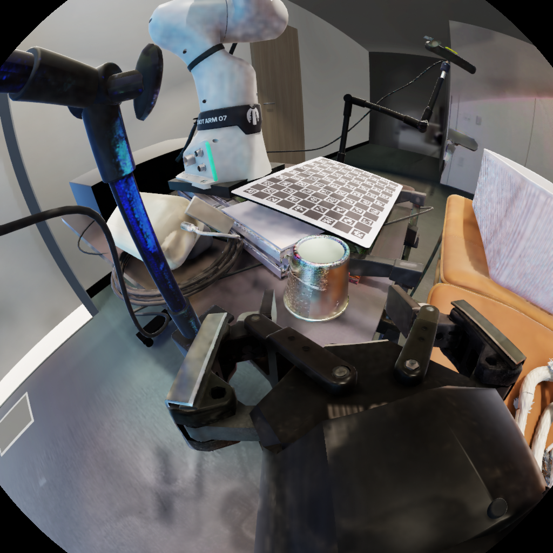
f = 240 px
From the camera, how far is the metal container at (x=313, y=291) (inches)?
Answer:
That's 8.7 in.
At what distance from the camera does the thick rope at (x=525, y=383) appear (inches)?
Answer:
Roughly 5.3 in from the viewpoint.
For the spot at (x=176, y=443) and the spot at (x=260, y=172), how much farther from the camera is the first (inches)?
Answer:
The spot at (x=176, y=443) is 11.8 in farther back.
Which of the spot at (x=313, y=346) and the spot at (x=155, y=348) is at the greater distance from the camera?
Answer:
The spot at (x=155, y=348) is farther.
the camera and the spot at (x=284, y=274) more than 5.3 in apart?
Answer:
yep
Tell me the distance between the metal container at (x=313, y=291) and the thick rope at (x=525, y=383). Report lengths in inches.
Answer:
roughly 10.4 in
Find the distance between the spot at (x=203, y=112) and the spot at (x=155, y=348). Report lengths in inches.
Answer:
43.3 in
